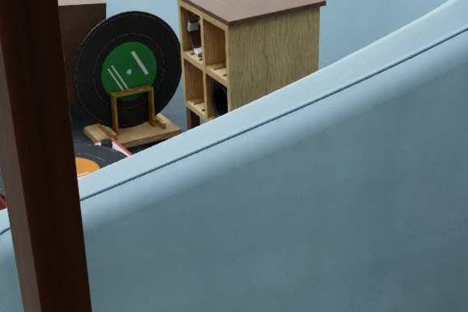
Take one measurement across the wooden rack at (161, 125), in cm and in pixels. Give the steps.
Real size ≈ 8.2 cm
Opposite edges: (123, 90), (135, 145)
Apparent size = √((135 - 123)² + (145 - 90)²) = 56 px
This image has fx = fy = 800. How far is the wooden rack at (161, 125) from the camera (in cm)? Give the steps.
Distance from the camera = focal length · real size / apparent size = 800 · 8.2 / 56 = 117.1 cm
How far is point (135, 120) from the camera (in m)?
1.210
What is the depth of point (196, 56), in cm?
106.2
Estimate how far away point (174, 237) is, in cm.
78.0
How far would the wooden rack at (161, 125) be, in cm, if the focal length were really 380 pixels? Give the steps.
Distance from the camera = focal length · real size / apparent size = 380 · 8.2 / 56 = 55.6 cm
